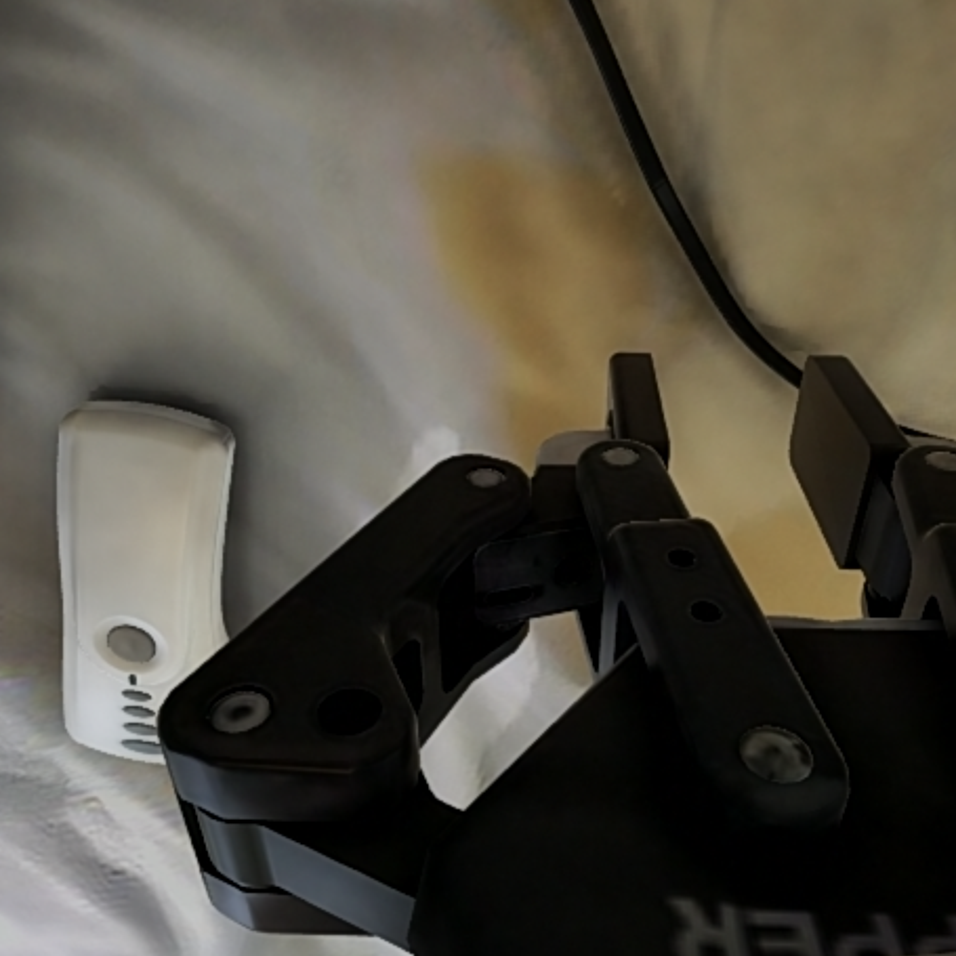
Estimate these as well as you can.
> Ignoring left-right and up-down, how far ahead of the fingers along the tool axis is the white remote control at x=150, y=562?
5.4 cm or so.
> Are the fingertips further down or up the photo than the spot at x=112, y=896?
The fingertips are further up in the photo.
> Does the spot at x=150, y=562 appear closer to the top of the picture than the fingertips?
No.
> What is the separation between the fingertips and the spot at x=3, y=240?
The spot at x=3, y=240 is 19.8 cm away.
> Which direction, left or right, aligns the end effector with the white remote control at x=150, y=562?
left
